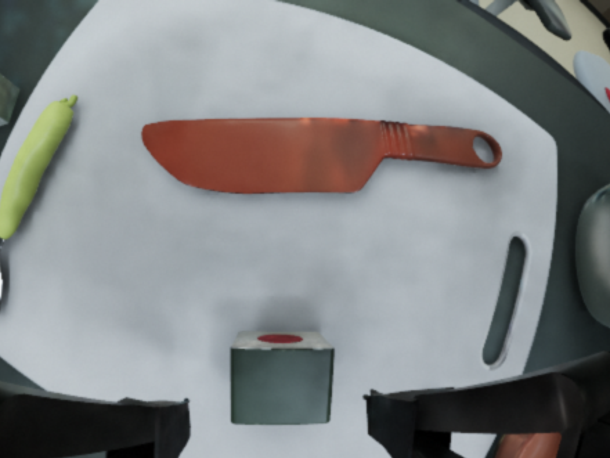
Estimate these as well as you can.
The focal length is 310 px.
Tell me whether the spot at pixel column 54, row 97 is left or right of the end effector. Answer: left
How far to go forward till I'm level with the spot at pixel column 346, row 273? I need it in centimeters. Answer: 4.0 centimeters.
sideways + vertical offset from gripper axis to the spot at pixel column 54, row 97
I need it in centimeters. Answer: Go 13.8 centimeters to the left and 16.0 centimeters up.
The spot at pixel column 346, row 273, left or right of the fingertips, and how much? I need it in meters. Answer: Close to 0.034 meters to the right.
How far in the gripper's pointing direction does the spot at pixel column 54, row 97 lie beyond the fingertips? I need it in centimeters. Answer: Estimated 3.9 centimeters.
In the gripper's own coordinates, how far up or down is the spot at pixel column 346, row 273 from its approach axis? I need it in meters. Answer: The gripper's vertical error to the spot at pixel column 346, row 273, expressed in its own frame, is 0.049 meters up.
